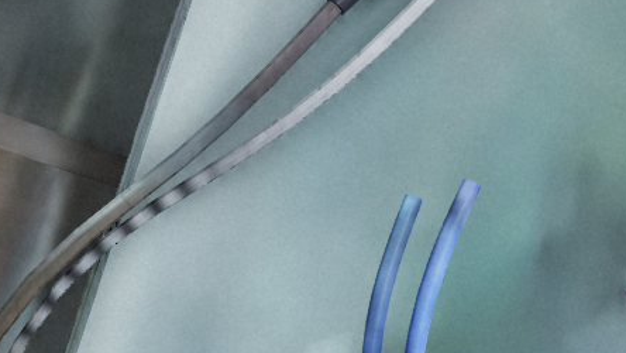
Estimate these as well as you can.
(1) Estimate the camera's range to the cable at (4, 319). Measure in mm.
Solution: roughly 175 millimeters
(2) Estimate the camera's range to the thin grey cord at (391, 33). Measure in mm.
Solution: roughly 184 millimeters
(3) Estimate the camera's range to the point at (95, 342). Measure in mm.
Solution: roughly 184 millimeters
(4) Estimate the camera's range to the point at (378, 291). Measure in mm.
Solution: roughly 92 millimeters
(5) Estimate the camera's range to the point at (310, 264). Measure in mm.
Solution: roughly 196 millimeters
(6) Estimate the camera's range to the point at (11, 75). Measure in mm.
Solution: roughly 873 millimeters
